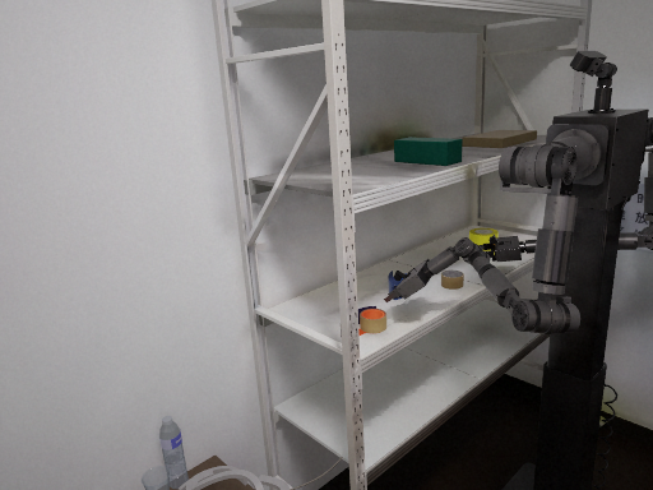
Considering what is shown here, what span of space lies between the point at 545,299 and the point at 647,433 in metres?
1.659

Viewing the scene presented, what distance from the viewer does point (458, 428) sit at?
256.7cm

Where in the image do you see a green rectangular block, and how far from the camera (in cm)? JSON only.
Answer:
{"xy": [438, 149], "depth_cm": 165.6}

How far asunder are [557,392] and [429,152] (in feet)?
3.052

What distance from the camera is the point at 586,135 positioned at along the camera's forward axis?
1.350m

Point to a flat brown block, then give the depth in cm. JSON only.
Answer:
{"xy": [522, 137], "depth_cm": 206.1}

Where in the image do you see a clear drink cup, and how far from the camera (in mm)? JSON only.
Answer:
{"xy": [158, 474], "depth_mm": 1627}

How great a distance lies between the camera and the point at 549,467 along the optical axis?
1.817 m

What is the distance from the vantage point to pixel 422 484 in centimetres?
222.6

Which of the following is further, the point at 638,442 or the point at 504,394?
the point at 504,394

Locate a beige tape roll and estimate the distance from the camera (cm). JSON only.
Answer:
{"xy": [371, 324], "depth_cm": 157.9}

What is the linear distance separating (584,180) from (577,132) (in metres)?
0.136

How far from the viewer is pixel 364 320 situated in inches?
62.55

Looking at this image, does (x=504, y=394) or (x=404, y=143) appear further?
(x=504, y=394)

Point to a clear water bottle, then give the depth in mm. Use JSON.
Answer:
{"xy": [175, 453], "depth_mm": 1600}

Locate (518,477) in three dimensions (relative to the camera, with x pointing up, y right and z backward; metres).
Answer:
(-1.011, 0.833, -2.176)

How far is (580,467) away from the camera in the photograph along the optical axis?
1734 millimetres

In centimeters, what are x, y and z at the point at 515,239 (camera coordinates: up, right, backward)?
(2.1, 69.5, -184.0)

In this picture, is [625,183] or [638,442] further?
[638,442]

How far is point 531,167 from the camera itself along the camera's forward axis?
3.988 ft

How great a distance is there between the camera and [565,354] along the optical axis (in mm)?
1670

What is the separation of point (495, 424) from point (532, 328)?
159.2 centimetres
